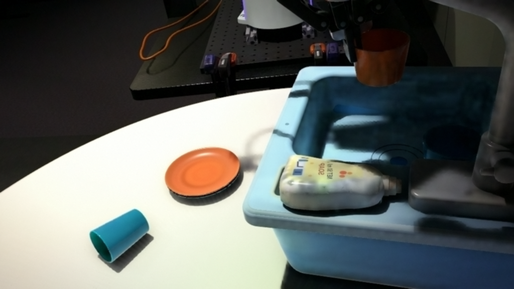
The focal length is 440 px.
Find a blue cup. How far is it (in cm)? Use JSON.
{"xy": [119, 240], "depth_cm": 46.2}
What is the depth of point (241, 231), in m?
0.487
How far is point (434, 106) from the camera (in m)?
0.527
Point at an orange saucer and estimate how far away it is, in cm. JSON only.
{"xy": [201, 165], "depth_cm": 58.2}
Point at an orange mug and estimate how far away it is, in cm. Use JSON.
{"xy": [378, 46], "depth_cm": 47.2}
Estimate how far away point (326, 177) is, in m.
0.351
